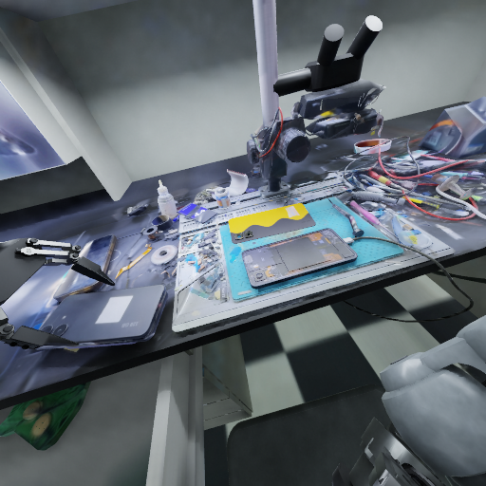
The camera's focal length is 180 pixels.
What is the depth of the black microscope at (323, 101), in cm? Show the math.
True size ≈ 18.6 cm
Opposite edges: (261, 99), (372, 103)
Size in the image = √((372 − 261)² + (103 − 99)²) = 111 px
Distance from the camera = focal length × true size / size in the image = 180 × 18.6 / 111 = 30.2 cm
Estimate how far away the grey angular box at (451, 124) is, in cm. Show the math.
True size ≈ 11.4 cm
Opposite edges: (451, 107), (451, 156)
Size in the image = 156 − 107 = 49 px
Distance from the camera = focal length × true size / size in the image = 180 × 11.4 / 49 = 41.9 cm
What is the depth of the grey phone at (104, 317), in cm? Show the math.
True size ≈ 17.7 cm
Opposite edges: (41, 325), (162, 311)
Size in the image = √((162 − 41)² + (325 − 311)²) = 122 px
Distance from the camera = focal length × true size / size in the image = 180 × 17.7 / 122 = 26.1 cm
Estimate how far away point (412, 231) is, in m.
0.293
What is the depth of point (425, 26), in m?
0.611
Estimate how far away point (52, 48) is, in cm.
49.7
